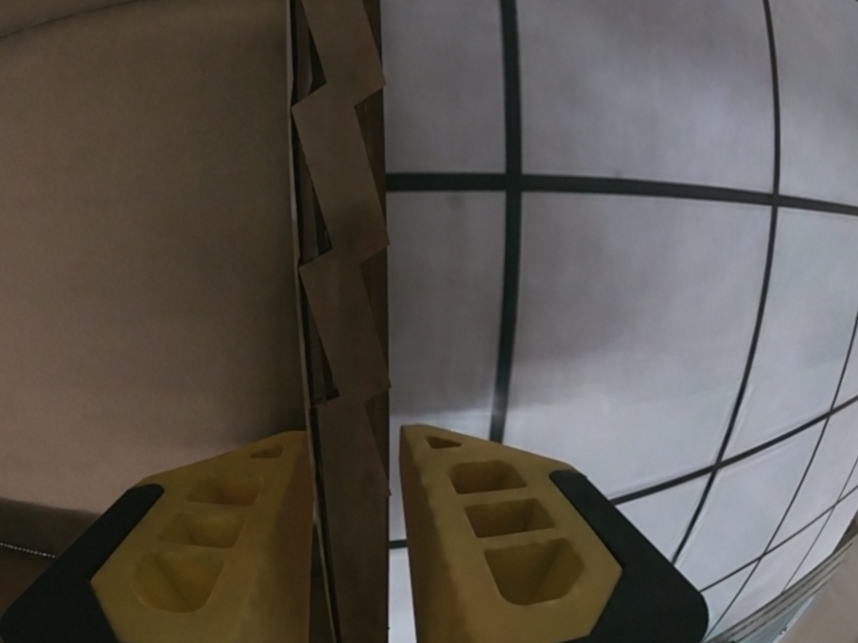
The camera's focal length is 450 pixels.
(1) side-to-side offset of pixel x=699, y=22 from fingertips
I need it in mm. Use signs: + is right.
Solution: 96
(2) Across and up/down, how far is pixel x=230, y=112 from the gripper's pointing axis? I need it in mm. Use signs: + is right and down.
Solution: -24, -66
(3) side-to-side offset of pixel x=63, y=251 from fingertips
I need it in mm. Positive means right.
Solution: -64
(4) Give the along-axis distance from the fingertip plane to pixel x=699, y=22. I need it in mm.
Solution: 38
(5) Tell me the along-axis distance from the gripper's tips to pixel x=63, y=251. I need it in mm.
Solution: 13
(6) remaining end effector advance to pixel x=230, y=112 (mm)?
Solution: 21
